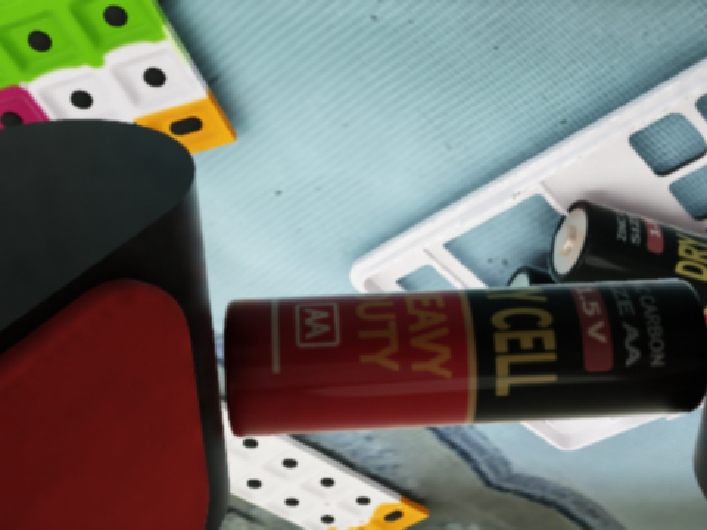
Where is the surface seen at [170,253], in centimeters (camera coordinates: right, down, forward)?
(-1.5, -0.1, 8.4)

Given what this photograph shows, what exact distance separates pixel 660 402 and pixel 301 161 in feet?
0.265

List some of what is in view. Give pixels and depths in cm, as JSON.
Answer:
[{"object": "red black battery", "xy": [433, 383], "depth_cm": 9.9}]

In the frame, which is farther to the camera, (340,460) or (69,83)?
(340,460)

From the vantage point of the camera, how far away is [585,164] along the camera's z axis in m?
0.160

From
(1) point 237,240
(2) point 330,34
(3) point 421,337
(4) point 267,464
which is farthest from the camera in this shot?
(4) point 267,464

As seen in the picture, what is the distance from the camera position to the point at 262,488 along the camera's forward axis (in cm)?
23.5

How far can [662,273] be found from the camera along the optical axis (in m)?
0.159

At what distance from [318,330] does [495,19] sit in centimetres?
6.5

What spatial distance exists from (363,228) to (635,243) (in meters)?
0.046

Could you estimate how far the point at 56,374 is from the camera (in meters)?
0.072

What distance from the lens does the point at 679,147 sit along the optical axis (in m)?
0.160

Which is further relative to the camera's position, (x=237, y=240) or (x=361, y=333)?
(x=237, y=240)

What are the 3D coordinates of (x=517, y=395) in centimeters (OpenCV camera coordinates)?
(1.6, 1.3, 10.0)

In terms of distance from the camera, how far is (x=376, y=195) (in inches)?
6.71

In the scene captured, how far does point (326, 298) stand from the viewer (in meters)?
0.103

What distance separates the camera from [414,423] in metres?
0.102

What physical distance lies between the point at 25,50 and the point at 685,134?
0.327 feet
